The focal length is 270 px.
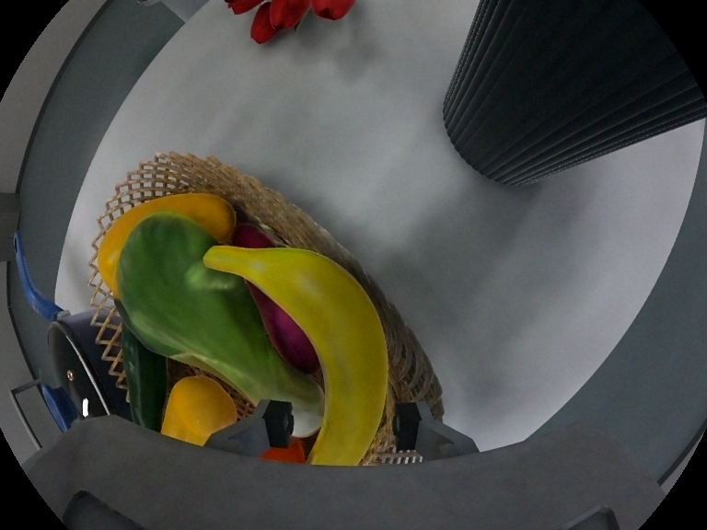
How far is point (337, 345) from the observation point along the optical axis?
4.47 inches

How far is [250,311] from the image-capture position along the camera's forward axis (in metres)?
0.135

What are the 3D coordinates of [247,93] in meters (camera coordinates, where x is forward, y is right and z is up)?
(0.187, -0.092, 0.149)

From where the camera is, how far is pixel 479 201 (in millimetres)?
173

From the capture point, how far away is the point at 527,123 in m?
0.086

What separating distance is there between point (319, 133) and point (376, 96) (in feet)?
0.171

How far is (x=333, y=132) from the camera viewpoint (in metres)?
0.182

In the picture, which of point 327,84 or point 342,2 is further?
point 327,84

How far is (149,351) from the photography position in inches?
6.42

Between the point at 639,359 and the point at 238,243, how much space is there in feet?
5.974

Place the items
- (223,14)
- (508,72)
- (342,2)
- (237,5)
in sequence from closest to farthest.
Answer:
1. (508,72)
2. (342,2)
3. (237,5)
4. (223,14)

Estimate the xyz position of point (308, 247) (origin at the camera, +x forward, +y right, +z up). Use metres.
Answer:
(0.155, -0.026, 0.010)

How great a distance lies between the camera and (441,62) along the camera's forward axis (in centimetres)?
16.3

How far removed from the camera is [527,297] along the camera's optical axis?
0.174 meters

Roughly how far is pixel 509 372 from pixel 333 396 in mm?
149

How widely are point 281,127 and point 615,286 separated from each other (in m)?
0.320

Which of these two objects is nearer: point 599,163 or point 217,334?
point 217,334
